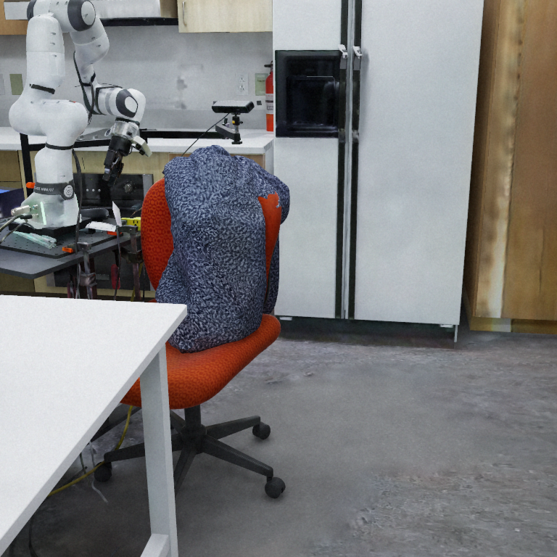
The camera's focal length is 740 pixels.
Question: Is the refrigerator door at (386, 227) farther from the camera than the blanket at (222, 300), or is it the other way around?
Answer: The refrigerator door.

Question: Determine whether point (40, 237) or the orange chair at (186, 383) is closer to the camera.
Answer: I'd say the orange chair at (186, 383).

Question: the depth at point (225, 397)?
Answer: 9.6 ft, roughly.

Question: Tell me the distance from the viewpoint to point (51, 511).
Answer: Around 7.4 ft.

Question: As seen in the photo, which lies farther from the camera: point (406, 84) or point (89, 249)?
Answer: Point (406, 84) is further away.

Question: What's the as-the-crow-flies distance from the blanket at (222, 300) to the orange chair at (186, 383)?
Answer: It's about 0.9 ft.

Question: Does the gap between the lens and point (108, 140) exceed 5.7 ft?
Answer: Yep.

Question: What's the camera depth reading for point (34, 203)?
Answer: Roughly 7.6 ft.

